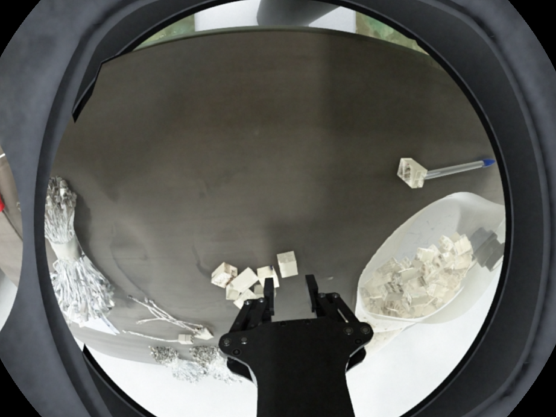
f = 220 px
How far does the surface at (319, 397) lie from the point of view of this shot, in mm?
69 mm
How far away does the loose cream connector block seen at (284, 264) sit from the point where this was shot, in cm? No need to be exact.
21 cm
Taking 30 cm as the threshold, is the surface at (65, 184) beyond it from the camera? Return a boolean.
false
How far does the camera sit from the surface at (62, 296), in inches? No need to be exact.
6 in
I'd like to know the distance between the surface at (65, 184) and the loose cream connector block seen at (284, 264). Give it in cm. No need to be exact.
23 cm
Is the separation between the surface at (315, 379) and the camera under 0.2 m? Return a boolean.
true
